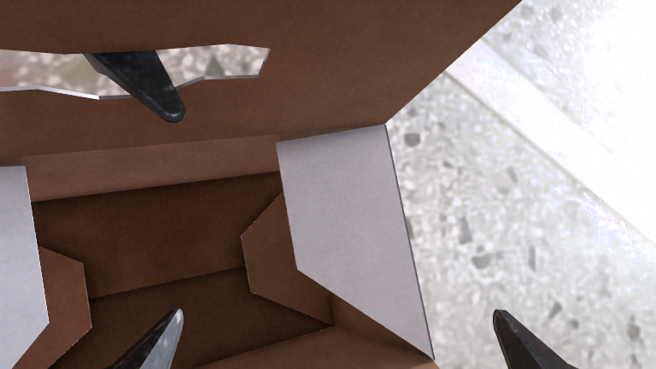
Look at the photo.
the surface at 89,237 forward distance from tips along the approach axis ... 17.2 cm
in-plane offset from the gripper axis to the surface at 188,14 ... 4.8 cm to the left, 8.8 cm up
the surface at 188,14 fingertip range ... 10.4 cm
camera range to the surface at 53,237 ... 33.1 cm
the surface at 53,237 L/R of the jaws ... left
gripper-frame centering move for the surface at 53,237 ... 21.4 cm to the left, 7.8 cm down
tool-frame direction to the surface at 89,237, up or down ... down
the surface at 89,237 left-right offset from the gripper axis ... 19.2 cm to the left
